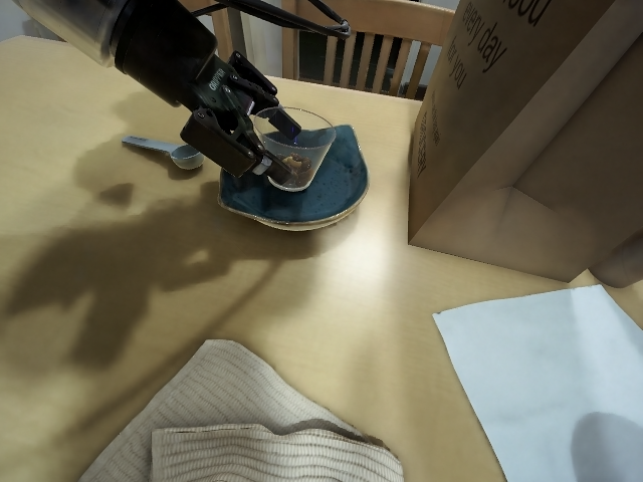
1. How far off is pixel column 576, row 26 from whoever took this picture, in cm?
~14cm.
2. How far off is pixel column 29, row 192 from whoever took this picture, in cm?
~32cm.
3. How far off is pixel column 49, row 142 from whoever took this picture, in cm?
~39cm.
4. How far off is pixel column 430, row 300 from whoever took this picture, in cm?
~26cm.
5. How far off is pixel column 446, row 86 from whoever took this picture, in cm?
~30cm.
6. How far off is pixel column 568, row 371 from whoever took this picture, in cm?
~23cm.
